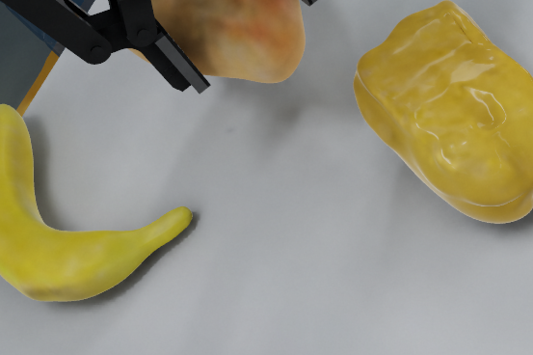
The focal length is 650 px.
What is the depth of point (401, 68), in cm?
26.4
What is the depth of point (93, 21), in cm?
26.6
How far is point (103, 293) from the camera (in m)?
0.322
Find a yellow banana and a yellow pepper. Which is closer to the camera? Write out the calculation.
Yellow banana: at (31, 265), depth ≈ 31.2 cm
Yellow pepper: at (437, 85), depth ≈ 25.3 cm
Compare the depths: 25.3 < 31.2
Closer to the camera: yellow pepper
